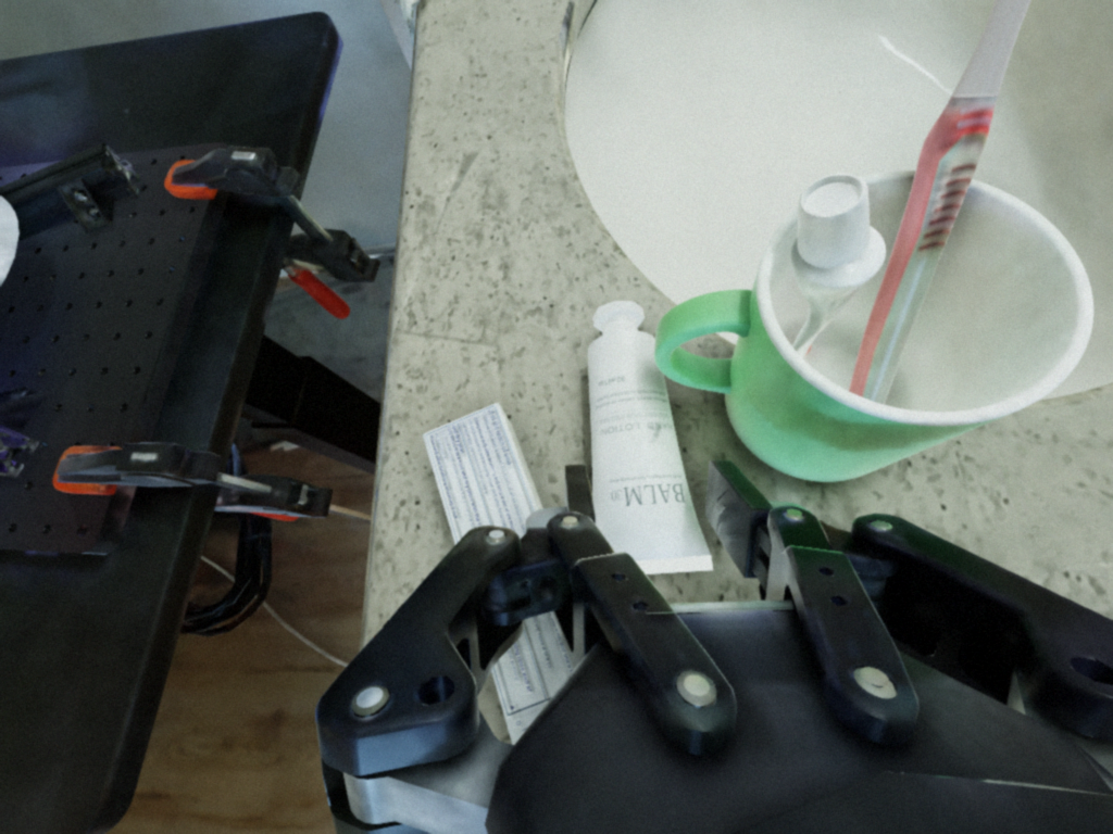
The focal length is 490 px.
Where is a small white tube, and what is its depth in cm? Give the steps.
Pixel: (823, 297)
Edges: (791, 253), (848, 301)
Size in pixels = √((848 − 791)² + (301 − 253)²) = 75 px
Real size ≈ 2.2 cm
Distance = focal length × real size ÷ size in pixels = 490 × 2.2 ÷ 75 = 14.4 cm
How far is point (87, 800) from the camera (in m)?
0.249
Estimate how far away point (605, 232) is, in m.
0.253
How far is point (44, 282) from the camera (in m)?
0.358
